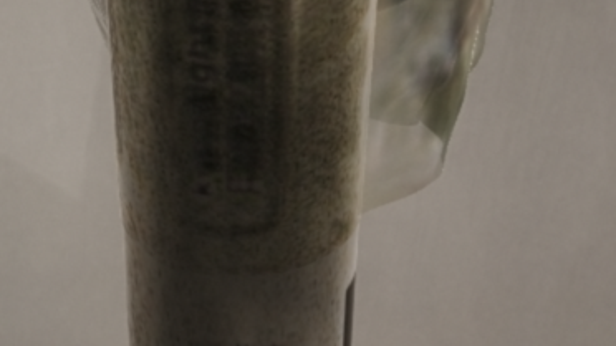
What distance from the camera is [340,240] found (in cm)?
8.8

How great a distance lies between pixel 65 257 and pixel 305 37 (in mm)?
110

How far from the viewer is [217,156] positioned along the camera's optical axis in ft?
0.27

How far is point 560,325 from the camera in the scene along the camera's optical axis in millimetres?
206

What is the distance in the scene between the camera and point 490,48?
0.19 metres

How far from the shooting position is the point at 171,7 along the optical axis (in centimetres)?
7.7

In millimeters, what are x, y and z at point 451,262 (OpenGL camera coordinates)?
(19, -12, -198)

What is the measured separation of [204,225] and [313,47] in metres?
0.01

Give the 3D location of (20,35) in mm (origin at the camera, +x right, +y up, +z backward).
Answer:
(-34, 16, -170)

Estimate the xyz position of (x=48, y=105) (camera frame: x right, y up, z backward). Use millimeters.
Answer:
(-31, 8, -174)

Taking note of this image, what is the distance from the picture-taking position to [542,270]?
20.2cm

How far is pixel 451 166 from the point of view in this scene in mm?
193

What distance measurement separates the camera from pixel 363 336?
0.20 meters

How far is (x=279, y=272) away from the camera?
0.282ft
